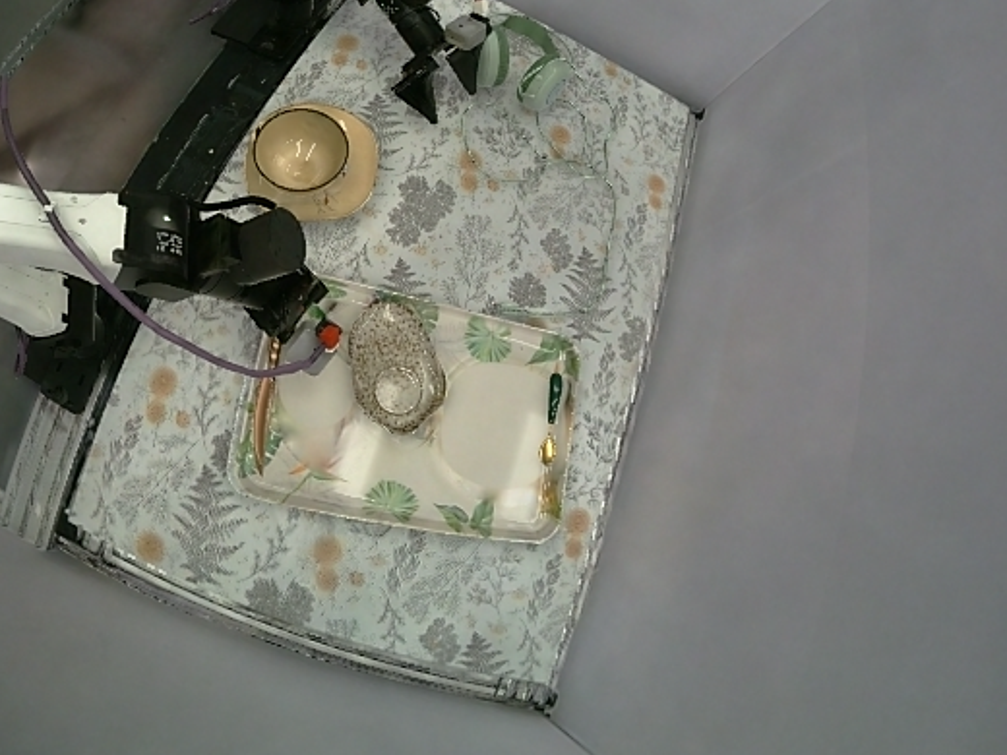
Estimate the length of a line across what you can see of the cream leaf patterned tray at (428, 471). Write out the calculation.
Real size ≈ 30.3 cm
Edges: (387, 524), (431, 302)
Apparent size = √((431 − 387)² + (524 − 302)²) = 226 px
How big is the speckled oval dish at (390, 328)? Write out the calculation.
Real size ≈ 17.6 cm
Edges: (366, 306), (418, 429)
Apparent size = √((418 − 366)² + (429 − 306)²) = 134 px
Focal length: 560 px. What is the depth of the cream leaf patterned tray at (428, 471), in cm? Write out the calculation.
Distance = focal length × real size / apparent size = 560 × 30.3 / 226 = 75.1 cm
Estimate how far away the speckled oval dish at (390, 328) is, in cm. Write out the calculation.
Distance = focal length × real size / apparent size = 560 × 17.6 / 134 = 73.6 cm
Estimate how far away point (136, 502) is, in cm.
55.0
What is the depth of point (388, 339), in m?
0.72
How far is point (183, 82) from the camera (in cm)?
70.1
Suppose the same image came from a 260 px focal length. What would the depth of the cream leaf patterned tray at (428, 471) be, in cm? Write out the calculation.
Distance = focal length × real size / apparent size = 260 × 30.3 / 226 = 34.9 cm
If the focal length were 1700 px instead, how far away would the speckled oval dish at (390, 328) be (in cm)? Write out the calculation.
Distance = focal length × real size / apparent size = 1700 × 17.6 / 134 = 223.3 cm
